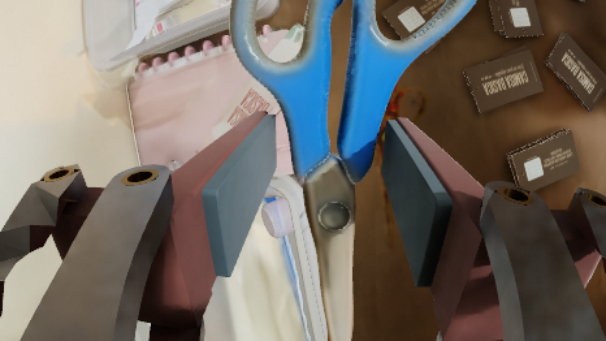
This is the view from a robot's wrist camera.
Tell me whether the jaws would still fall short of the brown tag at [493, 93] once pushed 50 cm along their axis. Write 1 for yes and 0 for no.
0
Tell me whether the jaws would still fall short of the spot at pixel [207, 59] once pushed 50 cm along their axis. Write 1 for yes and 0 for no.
0
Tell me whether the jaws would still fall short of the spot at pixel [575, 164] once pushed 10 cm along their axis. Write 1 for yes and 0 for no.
1
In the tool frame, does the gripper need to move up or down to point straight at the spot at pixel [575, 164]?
down
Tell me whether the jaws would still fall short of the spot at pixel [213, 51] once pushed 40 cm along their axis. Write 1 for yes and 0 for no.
0
